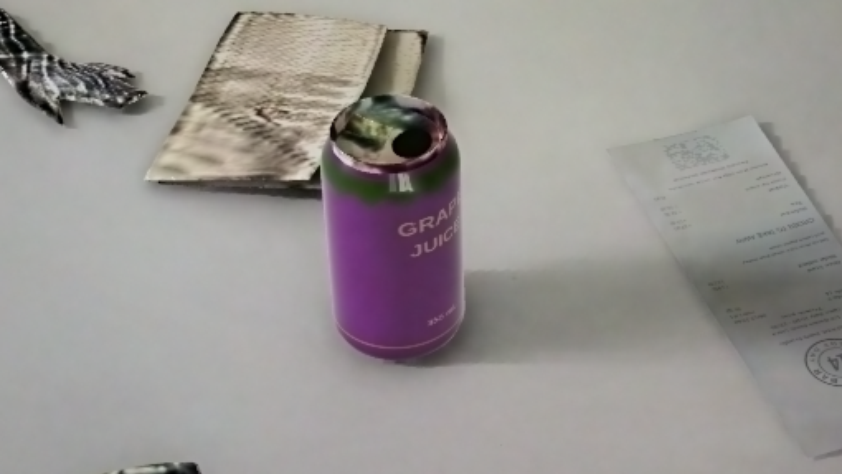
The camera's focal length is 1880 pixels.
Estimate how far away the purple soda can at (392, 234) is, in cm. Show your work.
Actual size ~ 13.0 cm
Opposite edges: (387, 94), (398, 359)
Apparent size = sqrt((398 - 387)**2 + (359 - 94)**2) = 265 px
Depth = focal length * actual size / apparent size = 1880 * 13.0 / 265 = 92.2 cm
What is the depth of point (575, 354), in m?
0.93
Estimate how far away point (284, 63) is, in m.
1.11
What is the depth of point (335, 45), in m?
1.12
